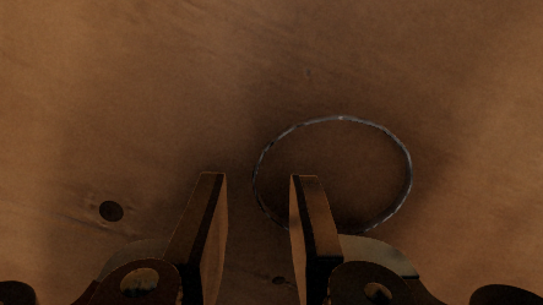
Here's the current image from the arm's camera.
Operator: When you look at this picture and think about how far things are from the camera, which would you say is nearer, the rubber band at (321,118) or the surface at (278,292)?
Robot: The rubber band at (321,118).
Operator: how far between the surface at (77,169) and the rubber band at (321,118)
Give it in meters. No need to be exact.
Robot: 0.08 m.
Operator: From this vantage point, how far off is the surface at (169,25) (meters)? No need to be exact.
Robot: 0.08 m.
